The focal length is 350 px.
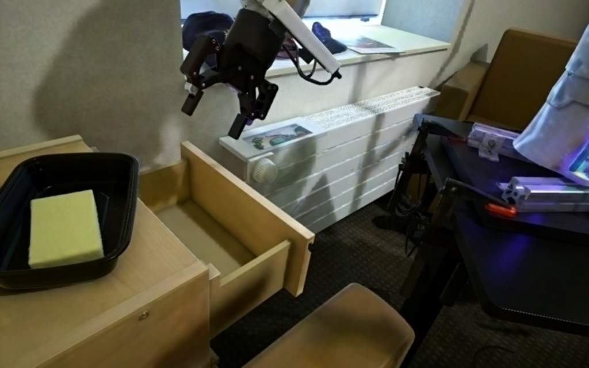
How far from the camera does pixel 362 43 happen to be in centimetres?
133.5

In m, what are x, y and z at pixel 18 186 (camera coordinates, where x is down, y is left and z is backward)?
(0.003, 0.345, -0.440)

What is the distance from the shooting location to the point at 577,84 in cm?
52.8

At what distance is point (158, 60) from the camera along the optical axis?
738 millimetres

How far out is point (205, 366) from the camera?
523mm

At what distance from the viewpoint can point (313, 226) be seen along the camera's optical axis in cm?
129.2

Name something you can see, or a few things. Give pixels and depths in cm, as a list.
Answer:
- printed magazine (368, 46): 130.6 cm
- thermostat knob (264, 170): 87.7 cm

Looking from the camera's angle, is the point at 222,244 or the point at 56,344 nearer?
the point at 56,344

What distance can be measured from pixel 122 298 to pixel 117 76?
0.497 metres

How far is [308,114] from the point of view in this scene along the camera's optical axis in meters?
1.160

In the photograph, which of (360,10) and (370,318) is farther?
(360,10)

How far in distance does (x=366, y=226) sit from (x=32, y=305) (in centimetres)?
147.4

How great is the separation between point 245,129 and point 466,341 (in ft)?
3.447

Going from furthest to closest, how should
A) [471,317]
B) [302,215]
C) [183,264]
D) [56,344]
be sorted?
[471,317], [302,215], [183,264], [56,344]

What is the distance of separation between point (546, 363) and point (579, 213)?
0.946 metres

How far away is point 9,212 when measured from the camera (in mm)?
411

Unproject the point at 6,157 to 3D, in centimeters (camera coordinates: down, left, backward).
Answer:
(-4.0, 44.2, -54.1)

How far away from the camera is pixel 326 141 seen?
1.083 meters
